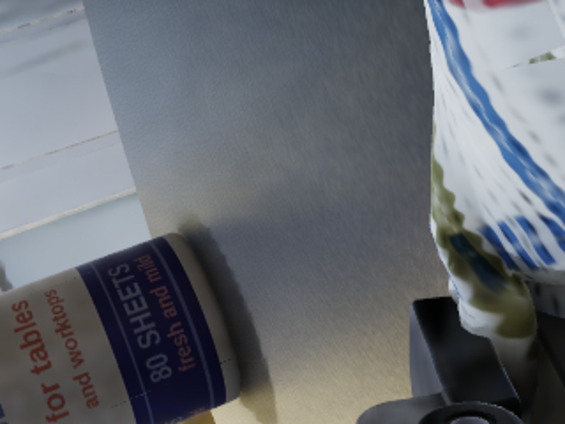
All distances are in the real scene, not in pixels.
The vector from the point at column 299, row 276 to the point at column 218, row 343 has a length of 7.3 inches.
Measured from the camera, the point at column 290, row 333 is 20.1 inches away.
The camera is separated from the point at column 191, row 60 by 19.9 inches.
